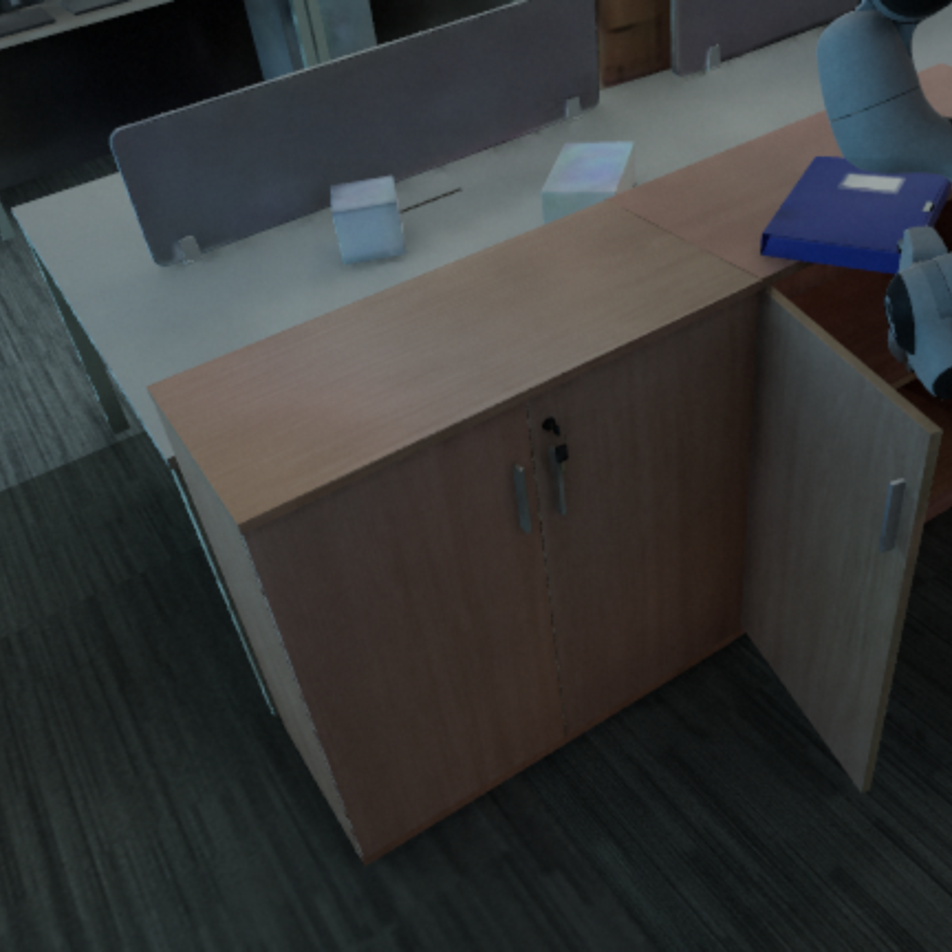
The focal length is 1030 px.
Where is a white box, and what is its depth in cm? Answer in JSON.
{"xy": [373, 201], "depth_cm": 211.1}
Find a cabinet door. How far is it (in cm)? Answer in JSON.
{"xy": [851, 455], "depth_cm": 152.8}
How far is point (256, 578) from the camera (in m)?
1.426
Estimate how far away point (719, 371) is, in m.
1.694
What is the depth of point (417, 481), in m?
1.466
